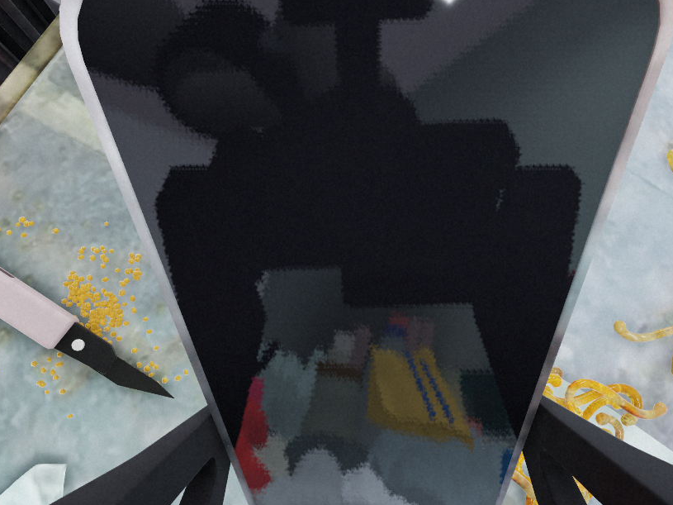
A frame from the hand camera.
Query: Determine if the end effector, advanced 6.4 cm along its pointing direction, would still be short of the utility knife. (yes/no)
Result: Yes
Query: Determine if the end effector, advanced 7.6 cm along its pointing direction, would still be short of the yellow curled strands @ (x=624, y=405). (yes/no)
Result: Yes
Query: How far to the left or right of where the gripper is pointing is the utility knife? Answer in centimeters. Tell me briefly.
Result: Probably 14.5 cm left.
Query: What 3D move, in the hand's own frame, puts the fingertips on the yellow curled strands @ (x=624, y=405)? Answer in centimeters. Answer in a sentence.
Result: In the end effector's own frame, reaching the yellow curled strands @ (x=624, y=405) takes a move of 15.3 cm right, 9.3 cm down and 10.9 cm forward.
